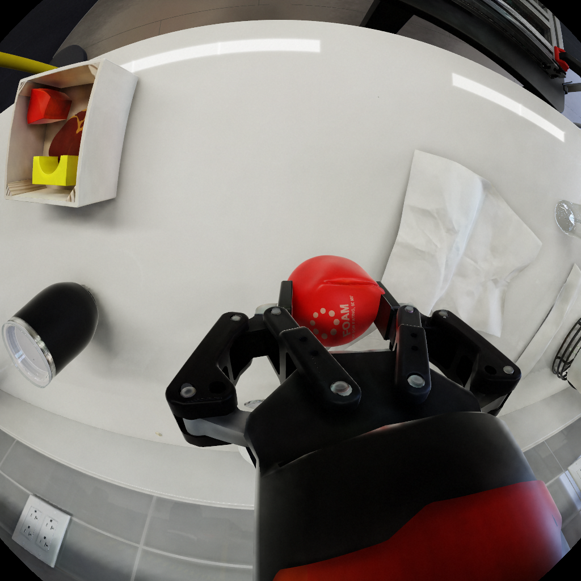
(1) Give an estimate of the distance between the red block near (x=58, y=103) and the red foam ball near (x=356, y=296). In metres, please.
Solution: about 0.343 meters
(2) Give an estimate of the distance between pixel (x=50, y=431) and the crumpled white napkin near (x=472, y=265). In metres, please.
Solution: about 0.803 meters
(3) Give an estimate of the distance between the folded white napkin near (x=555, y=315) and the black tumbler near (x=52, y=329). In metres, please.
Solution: about 0.713 meters
